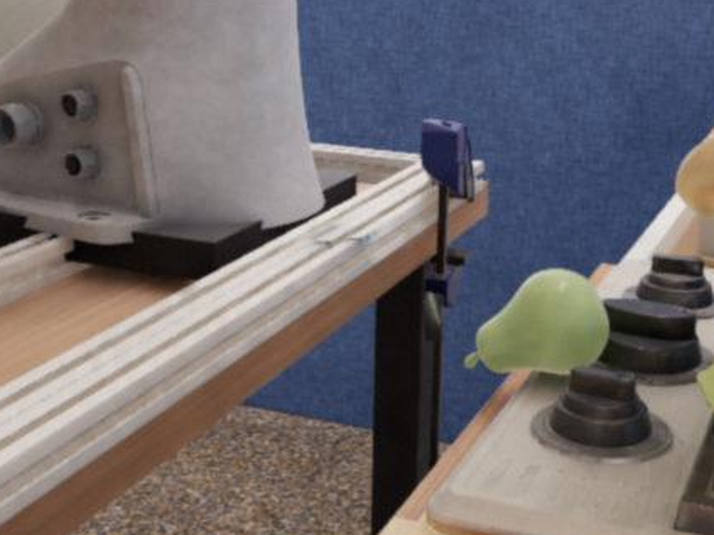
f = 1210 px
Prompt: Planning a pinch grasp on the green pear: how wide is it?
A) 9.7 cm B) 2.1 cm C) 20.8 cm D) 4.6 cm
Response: D

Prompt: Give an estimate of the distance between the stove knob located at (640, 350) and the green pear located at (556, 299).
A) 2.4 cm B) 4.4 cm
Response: B

